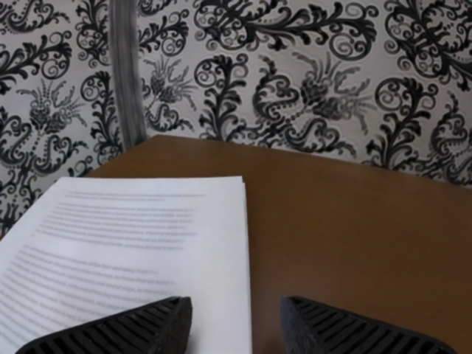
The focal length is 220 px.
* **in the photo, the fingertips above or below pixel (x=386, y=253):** below
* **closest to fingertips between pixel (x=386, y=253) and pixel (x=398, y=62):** pixel (x=386, y=253)
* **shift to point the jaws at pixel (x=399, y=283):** 0.104 metres to the right, 0.027 metres down
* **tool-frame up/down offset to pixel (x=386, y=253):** 0.015 metres down
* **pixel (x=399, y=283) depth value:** 0.100 metres
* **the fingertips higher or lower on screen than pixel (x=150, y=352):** higher
